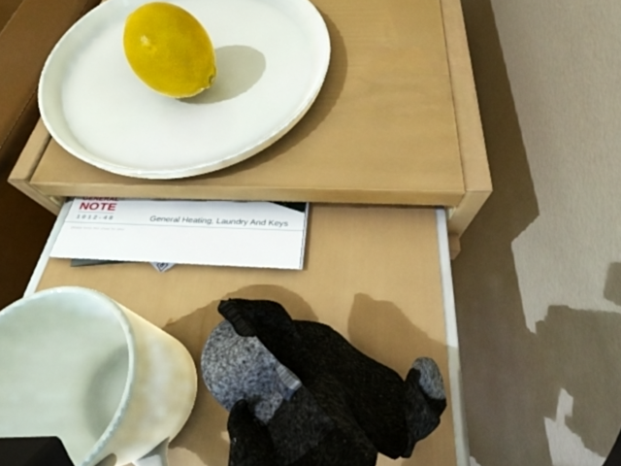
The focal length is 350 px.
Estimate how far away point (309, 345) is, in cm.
20.1
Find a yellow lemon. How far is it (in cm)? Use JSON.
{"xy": [166, 64], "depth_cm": 26.2}
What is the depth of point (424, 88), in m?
0.30
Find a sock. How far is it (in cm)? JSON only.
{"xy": [288, 444], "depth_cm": 13.8}
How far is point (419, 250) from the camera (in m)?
0.28
